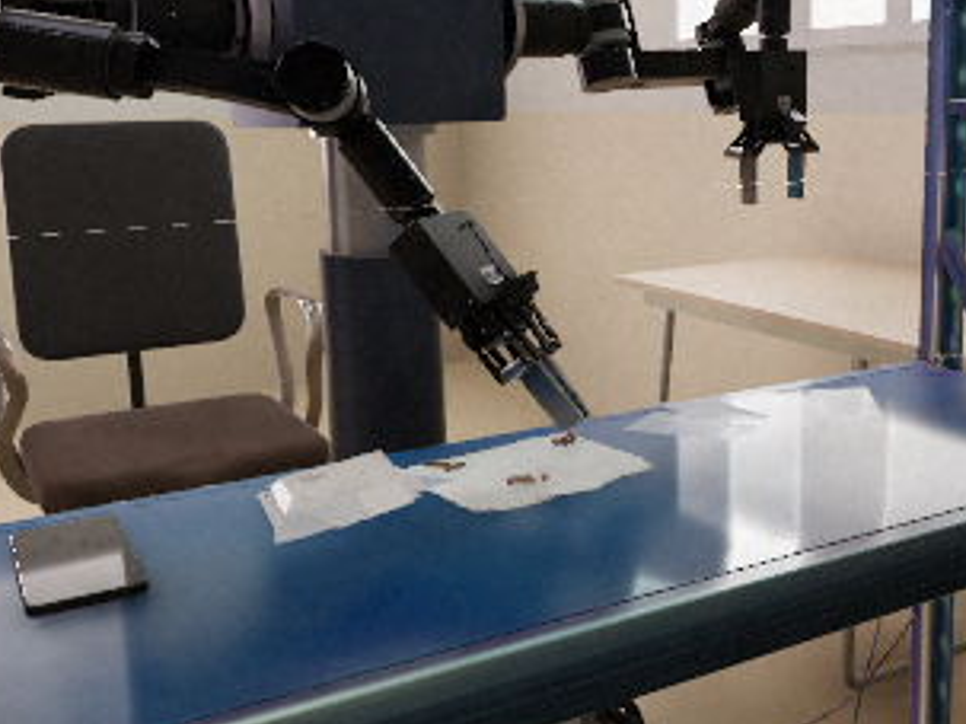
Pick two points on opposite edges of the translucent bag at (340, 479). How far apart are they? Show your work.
Real size ≈ 9.1 cm
Edge pixels: (277, 499), (391, 464)
Size in the image = sqrt((391 - 277)^2 + (499 - 464)^2) = 119 px
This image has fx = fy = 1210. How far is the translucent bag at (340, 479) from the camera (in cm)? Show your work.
Depth = focal length * real size / size in the image = 1210 * 9.1 / 119 = 92.5 cm
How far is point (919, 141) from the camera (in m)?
2.615
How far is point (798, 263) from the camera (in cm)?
277.3
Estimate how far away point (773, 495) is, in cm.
94.9
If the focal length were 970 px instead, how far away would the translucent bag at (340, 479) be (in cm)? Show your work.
Depth = focal length * real size / size in the image = 970 * 9.1 / 119 = 74.2 cm
